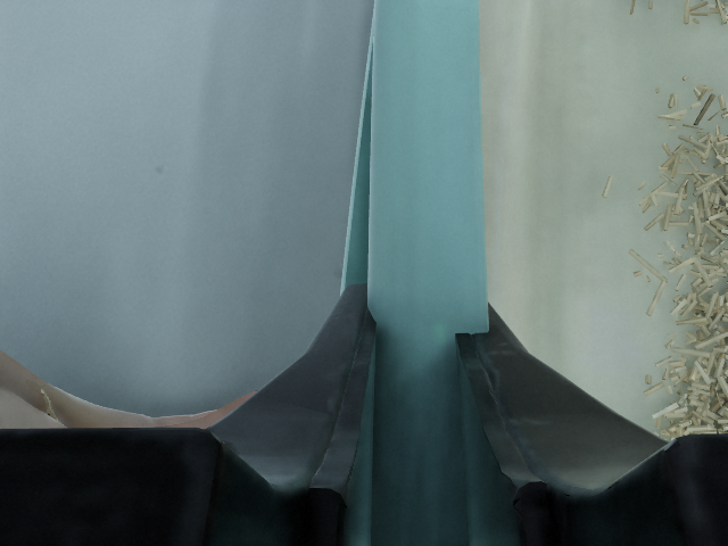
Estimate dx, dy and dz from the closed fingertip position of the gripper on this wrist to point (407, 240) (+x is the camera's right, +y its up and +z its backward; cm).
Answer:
(-0.1, 0.6, 2.2)

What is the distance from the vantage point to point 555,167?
10.84 inches

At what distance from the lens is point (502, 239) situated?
0.759 ft

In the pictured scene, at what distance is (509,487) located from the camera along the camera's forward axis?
69 mm

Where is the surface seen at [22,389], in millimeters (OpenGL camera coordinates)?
(-92, -31, -235)

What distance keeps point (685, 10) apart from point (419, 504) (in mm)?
226

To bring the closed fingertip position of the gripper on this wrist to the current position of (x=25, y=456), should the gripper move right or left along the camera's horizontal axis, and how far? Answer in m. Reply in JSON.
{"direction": "left", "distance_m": 0.021}

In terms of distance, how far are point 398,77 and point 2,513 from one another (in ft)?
0.326

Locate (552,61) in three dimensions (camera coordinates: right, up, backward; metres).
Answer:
(0.062, 0.070, -0.289)

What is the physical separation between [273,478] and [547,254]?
0.681ft

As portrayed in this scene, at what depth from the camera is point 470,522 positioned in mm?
112

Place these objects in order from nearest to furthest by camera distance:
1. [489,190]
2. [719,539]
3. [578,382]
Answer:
[719,539] < [489,190] < [578,382]

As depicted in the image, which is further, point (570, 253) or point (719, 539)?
point (570, 253)

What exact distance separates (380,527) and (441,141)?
0.181ft

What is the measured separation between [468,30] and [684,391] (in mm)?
156

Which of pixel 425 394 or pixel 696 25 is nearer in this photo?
pixel 425 394

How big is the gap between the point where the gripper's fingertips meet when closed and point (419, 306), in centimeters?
2.4

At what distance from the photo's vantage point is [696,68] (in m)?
0.279

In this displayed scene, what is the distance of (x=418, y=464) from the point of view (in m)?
0.120

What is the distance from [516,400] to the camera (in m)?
0.093

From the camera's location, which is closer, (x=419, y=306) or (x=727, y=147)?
(x=419, y=306)

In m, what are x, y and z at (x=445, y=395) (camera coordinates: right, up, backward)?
(0.011, -0.017, -0.119)

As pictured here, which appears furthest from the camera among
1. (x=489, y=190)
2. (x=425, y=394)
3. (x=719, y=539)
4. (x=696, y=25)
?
(x=696, y=25)

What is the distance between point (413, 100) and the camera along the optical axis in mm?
123

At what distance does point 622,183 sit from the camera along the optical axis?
0.273 metres

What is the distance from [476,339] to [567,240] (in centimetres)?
16.0

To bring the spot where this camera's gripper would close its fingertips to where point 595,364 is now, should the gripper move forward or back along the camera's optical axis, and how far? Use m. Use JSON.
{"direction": "forward", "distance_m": 0.109}
